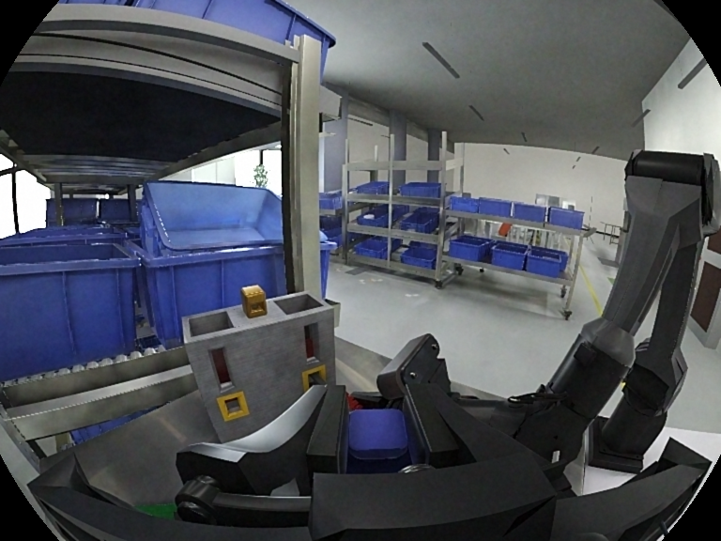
Tell me the distance between the camera and the spot at pixel column 91, row 320. Give it in inches. No need to be exact.
12 inches
Depth estimate for the spot at pixel column 285, row 157, please. Give it in inches. No need to be exact.
19 inches
Depth-wise, which is further back, the spot at pixel column 672, row 287 or the spot at pixel column 306, row 333?
the spot at pixel column 306, row 333
distance camera the spot at pixel column 223, row 131
Give it in inches. No need to be exact.
26 inches
